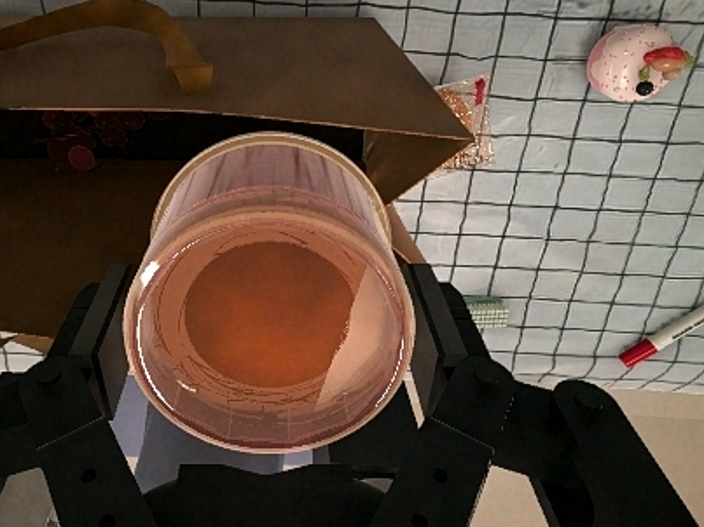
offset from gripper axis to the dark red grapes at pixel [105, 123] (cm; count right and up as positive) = -15, -7
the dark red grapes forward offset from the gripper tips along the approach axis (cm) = 31
